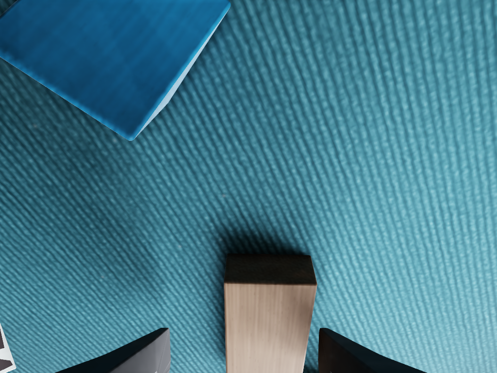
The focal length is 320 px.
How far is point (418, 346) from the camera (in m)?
0.125
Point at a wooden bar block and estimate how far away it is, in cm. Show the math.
Position in the image: (257, 300)
Endpoints: (224, 313), (312, 313)
Apparent span = 312 − 224 = 88 px
Real span ≈ 2.7 cm
Depth = focal length × real span / apparent span = 320 × 2.7 / 88 = 9.8 cm
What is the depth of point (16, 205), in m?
0.097
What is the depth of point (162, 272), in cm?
10.8
